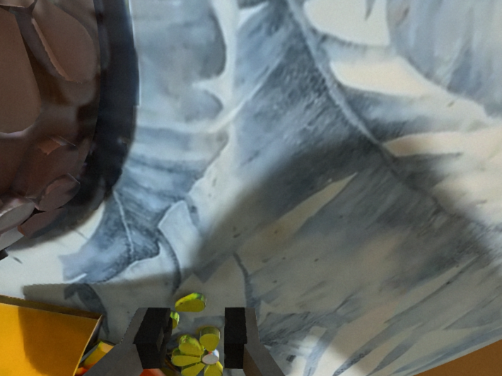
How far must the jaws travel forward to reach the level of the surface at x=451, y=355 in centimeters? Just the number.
2.4
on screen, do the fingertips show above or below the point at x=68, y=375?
above
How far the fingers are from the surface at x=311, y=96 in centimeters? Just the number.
11.3
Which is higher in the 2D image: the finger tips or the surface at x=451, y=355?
the finger tips
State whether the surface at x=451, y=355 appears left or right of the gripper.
right
